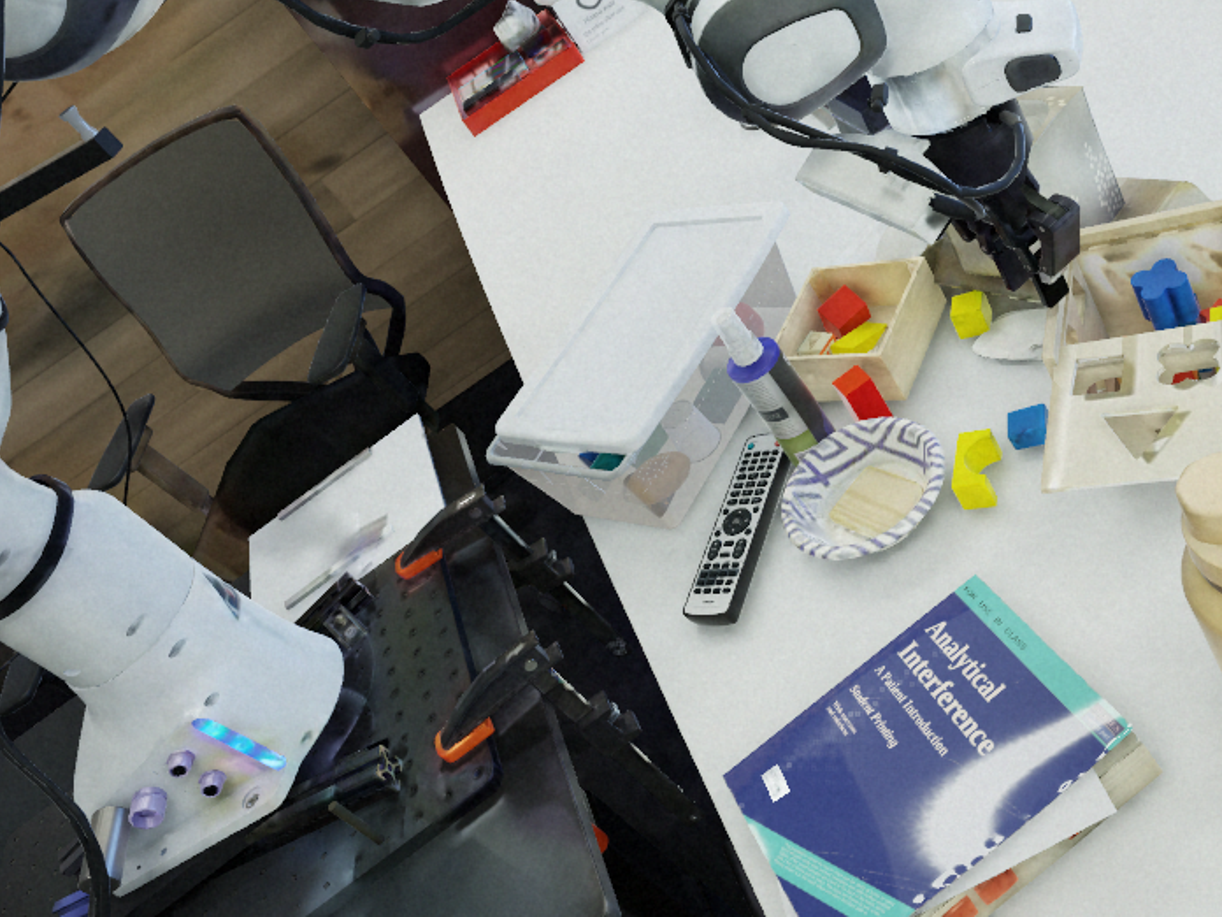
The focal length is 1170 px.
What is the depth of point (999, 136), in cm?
74.2
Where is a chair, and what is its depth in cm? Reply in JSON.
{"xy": [197, 199], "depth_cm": 221.3}
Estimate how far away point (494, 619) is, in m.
0.93
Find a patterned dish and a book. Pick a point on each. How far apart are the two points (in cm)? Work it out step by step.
Patterned dish: pixel (885, 450), depth ≈ 103.9 cm
Book: pixel (876, 814), depth ≈ 76.2 cm
Gap across the image ≈ 21.9 cm
Depth gap = 103.9 − 76.2 = 27.7 cm
Straight-line distance = √(gap across the image² + depth gap²) = √(21.9² + 27.7²) = 35.3 cm
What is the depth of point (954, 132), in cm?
74.0
